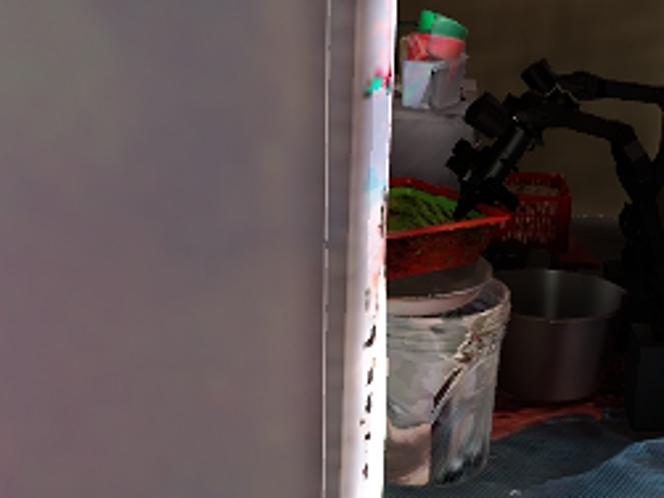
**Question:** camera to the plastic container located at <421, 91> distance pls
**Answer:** 2.43 metres.

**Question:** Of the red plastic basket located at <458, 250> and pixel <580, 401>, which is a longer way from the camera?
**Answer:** Pixel <580, 401> is the more distant one.

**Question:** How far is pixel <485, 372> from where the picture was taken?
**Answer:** That's 2.26 metres.

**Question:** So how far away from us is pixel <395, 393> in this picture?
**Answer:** Roughly 2.24 metres from the viewpoint.

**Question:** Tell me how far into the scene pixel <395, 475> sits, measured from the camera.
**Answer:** 2.29 metres, roughly.

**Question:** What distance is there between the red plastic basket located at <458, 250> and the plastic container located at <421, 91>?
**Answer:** Looks like 0.36 metres.

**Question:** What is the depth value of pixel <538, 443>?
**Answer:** About 2.47 metres from the camera.

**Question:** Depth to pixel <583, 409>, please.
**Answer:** Approximately 2.61 metres.

